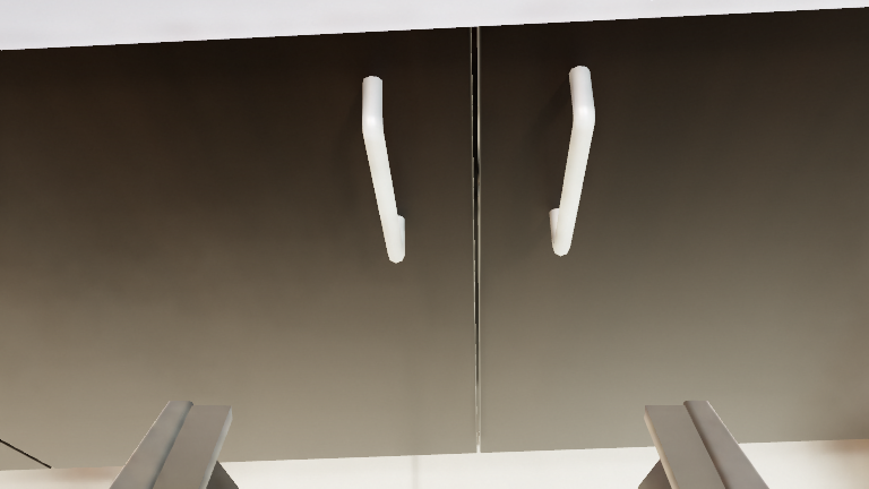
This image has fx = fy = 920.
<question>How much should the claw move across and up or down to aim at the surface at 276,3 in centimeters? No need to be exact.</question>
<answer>5 centimetres left and 7 centimetres up in the gripper's frame.</answer>
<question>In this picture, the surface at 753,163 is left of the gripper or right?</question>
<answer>I'm going with right.</answer>
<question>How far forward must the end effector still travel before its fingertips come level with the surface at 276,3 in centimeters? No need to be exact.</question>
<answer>14 centimetres in the pointing direction.</answer>
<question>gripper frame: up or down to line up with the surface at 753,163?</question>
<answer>In the gripper's own frame, pointing straight at the surface at 753,163 requires the gripper to move down.</answer>
